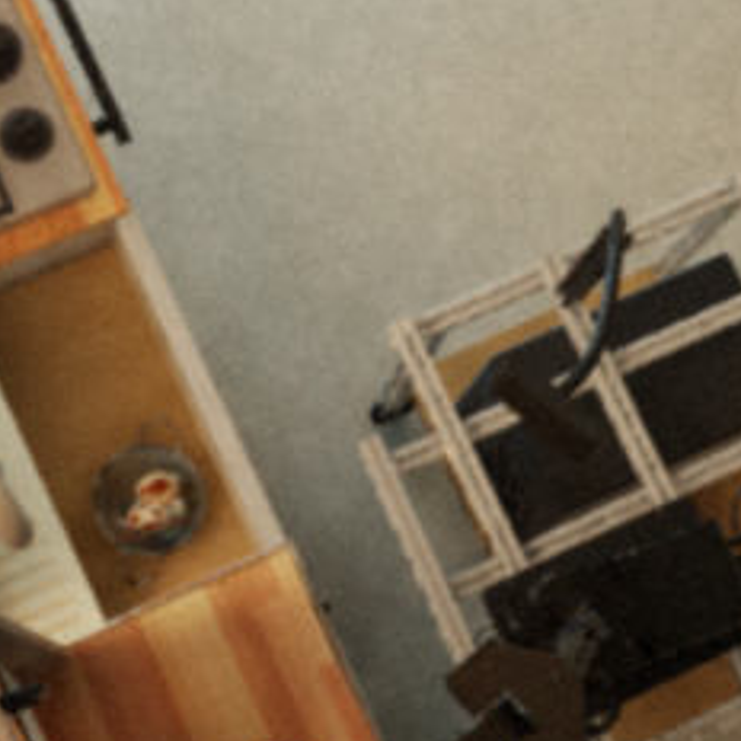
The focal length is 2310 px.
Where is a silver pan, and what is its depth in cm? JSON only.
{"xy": [110, 499], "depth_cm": 201.1}
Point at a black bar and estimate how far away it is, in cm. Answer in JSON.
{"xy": [100, 94], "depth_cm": 203.4}
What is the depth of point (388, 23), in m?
2.576
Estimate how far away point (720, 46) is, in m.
2.622
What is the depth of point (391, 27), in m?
2.576
